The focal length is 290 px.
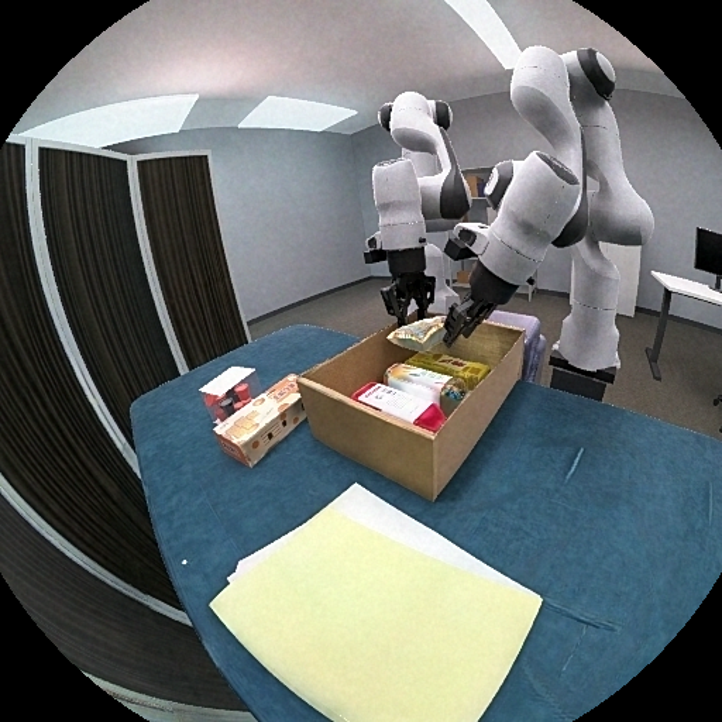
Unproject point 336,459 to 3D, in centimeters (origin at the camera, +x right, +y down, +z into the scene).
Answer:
(-4.0, 15.7, 44.3)

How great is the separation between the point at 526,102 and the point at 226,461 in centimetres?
82.6

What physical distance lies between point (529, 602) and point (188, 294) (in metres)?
1.680

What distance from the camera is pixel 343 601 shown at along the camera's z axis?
22.6 centimetres

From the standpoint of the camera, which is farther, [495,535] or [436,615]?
[495,535]

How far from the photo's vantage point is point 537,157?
234 mm

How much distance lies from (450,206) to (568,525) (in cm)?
56.1

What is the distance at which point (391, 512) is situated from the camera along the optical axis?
1.091 ft

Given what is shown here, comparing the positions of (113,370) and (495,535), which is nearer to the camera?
(495,535)

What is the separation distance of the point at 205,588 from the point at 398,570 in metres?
0.240

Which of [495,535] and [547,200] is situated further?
[495,535]

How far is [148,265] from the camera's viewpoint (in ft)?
3.539

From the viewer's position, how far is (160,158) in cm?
96.3

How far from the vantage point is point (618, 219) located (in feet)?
1.099

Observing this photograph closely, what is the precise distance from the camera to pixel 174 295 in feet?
4.072

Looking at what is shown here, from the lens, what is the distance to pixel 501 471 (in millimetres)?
360

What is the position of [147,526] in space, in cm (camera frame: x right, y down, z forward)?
(-75.1, 58.3, 69.7)
